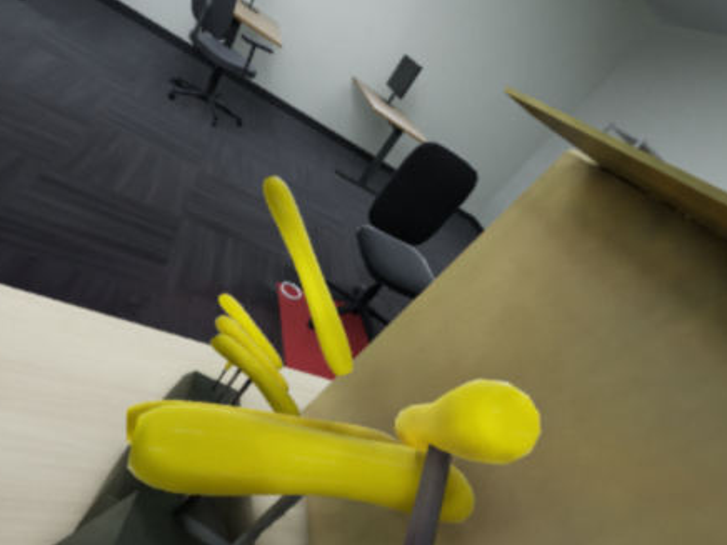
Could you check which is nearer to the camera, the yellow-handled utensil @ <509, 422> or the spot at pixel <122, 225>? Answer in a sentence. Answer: Between the yellow-handled utensil @ <509, 422> and the spot at pixel <122, 225>, the one that comes first in depth is the yellow-handled utensil @ <509, 422>.
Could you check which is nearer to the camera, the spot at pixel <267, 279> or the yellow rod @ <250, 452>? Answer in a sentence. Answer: Between the spot at pixel <267, 279> and the yellow rod @ <250, 452>, the one that comes first in depth is the yellow rod @ <250, 452>.
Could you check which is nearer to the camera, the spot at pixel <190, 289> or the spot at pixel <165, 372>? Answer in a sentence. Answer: Between the spot at pixel <190, 289> and the spot at pixel <165, 372>, the one that comes first in depth is the spot at pixel <165, 372>.
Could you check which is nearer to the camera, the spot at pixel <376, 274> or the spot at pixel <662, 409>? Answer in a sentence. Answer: Between the spot at pixel <376, 274> and the spot at pixel <662, 409>, the one that comes first in depth is the spot at pixel <662, 409>.
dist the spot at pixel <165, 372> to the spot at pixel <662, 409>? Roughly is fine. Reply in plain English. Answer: Straight-line distance, the spot at pixel <165, 372> to the spot at pixel <662, 409>: 0.3 m.
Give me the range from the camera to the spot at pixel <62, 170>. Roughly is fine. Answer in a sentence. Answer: The camera is separated from the spot at pixel <62, 170> by 1.6 m.
